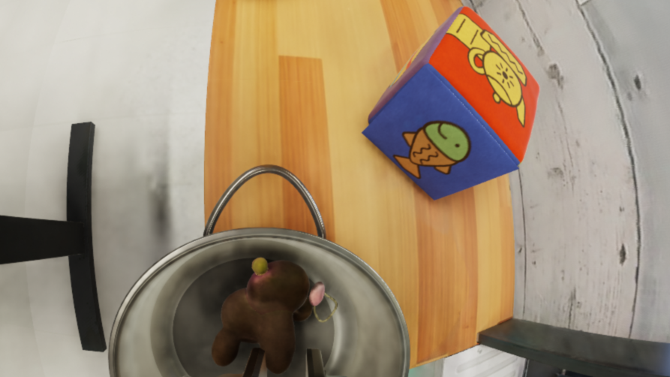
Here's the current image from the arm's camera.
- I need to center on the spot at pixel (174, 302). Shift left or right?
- Left.
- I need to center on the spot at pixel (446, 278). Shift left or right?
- Right.
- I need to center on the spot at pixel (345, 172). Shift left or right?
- Right.
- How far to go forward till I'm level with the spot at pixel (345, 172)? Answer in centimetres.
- 3.6 centimetres.
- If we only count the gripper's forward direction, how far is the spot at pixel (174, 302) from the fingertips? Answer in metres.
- 0.012 metres.
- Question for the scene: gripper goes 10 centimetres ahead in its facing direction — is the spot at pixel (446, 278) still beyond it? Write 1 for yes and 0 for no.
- 0
